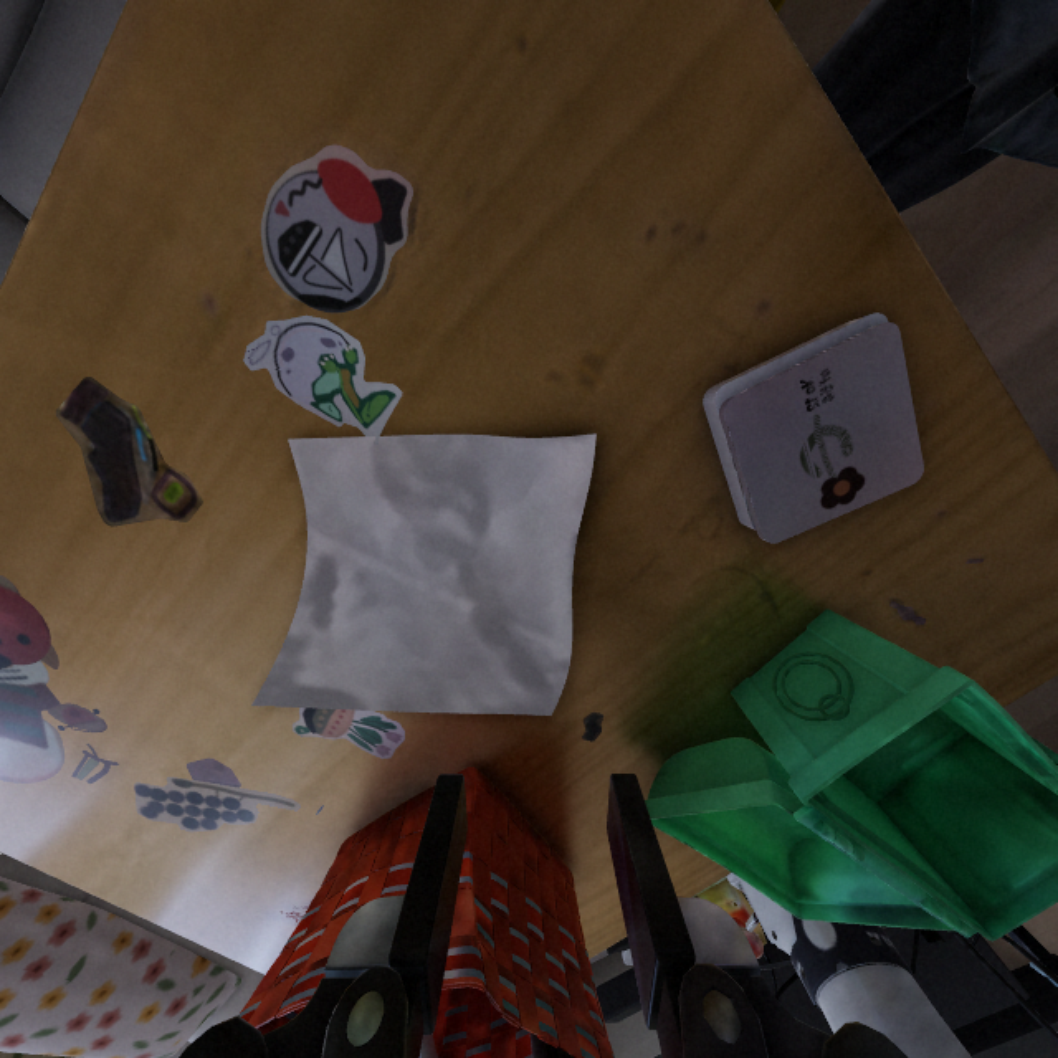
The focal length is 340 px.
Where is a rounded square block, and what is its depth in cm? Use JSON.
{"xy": [867, 435], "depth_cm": 14.3}
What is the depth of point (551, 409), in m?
0.154
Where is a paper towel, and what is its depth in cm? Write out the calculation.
Pixel: (485, 559)
Endpoints: (305, 564), (571, 575)
Span in the image = sqrt((571 - 305)^2 + (575 - 564)^2) = 266 px
Physical span ≈ 13.4 cm
Distance = focal length * physical span / span in the image = 340 * 13.4 / 266 = 17.1 cm
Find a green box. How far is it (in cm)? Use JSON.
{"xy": [938, 829], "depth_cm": 18.9}
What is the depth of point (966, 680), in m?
0.122
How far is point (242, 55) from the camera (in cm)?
12.0
